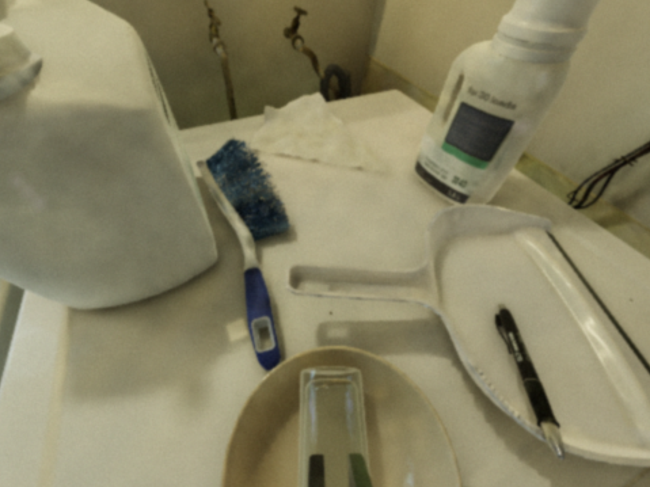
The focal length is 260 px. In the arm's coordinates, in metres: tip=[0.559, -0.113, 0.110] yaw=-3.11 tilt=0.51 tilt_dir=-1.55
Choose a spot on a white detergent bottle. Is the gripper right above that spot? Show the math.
White detergent bottle: pixel (494, 113)
Going straight down, the gripper lands at: (331, 471)
Offset right in the image ≈ 0.178 m
Offset up in the image ≈ 0.296 m
Image right, in the arm's axes = (cos(yaw), sin(yaw)) = (cos(-3.11), sin(-3.11)) = (-1.000, -0.032)
Image up, in the arm's axes = (-sin(yaw), cos(yaw)) = (0.032, -1.000)
Move = offset right × image right + offset up × image up = 0.178 × (-1.000, -0.032) + 0.296 × (0.032, -1.000) = (-0.169, -0.302) m
New position = tip + move = (0.559, -0.113) + (-0.169, -0.302) = (0.390, -0.415) m
Distance to move = √((-0.169)² + (-0.302)²) = 0.346 m
Lined up (within 0.02 m)? 0.346 ≥ 0.02, so no
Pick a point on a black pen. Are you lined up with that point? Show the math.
Black pen: pixel (520, 354)
Going straight down, the gripper lands at: (331, 471)
Offset right in the image ≈ 0.155 m
Offset up in the image ≈ 0.072 m
Image right, in the arm's axes = (cos(yaw), sin(yaw)) = (cos(-3.11), sin(-3.11)) = (-1.000, -0.032)
Image up, in the arm's axes = (-sin(yaw), cos(yaw)) = (0.032, -1.000)
Move = offset right × image right + offset up × image up = 0.155 × (-1.000, -0.032) + 0.072 × (0.032, -1.000) = (-0.153, -0.077) m
New position = tip + move = (0.559, -0.113) + (-0.153, -0.077) = (0.406, -0.190) m
Distance to move = √((-0.153)² + (-0.077)²) = 0.171 m
Lined up (within 0.02 m)? 0.171 ≥ 0.02, so no
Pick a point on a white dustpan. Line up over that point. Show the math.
White dustpan: pixel (599, 366)
Going straight down, the gripper lands at: (331, 471)
Offset right in the image ≈ 0.248 m
Offset up in the image ≈ 0.071 m
Image right, in the arm's axes = (cos(yaw), sin(yaw)) = (cos(-3.11), sin(-3.11)) = (-1.000, -0.032)
Image up, in the arm's axes = (-sin(yaw), cos(yaw)) = (0.032, -1.000)
Move = offset right × image right + offset up × image up = 0.248 × (-1.000, -0.032) + 0.071 × (0.032, -1.000) = (-0.246, -0.079) m
New position = tip + move = (0.559, -0.113) + (-0.246, -0.079) = (0.313, -0.192) m
Distance to move = √((-0.246)² + (-0.079)²) = 0.258 m
Lined up already (within 0.02 m)? 0.258 ≥ 0.02, so no
